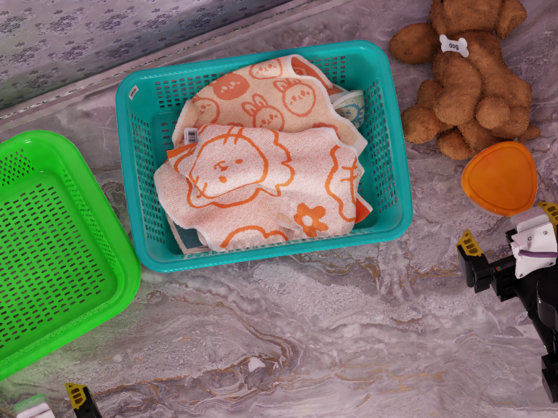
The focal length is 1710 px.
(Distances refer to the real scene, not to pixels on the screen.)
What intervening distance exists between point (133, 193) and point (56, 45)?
209 mm

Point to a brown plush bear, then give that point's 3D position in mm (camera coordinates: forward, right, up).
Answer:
(463,27), at (2233, 240, 237)

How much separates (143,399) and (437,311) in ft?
1.315

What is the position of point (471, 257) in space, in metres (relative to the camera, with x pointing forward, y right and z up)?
(2.124, 0.238, -0.061)

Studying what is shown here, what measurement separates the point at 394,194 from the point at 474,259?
0.471 feet

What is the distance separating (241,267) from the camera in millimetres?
2257

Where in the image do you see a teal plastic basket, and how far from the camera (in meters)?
(399, 216), 2.172 meters

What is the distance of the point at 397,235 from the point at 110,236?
36.2 centimetres

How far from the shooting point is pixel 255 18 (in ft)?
7.619

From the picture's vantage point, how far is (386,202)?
2.221 m

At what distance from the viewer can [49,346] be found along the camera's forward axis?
2136 mm

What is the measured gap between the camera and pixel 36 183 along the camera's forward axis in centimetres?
227.1

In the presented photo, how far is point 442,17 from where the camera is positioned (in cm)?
224.9

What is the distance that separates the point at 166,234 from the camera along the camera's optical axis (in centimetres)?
225.8

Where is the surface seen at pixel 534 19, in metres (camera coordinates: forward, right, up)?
(2.319, 0.345, 0.256)

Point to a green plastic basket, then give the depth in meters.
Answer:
(91, 210), 2.169 meters

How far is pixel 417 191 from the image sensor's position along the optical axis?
2276 millimetres
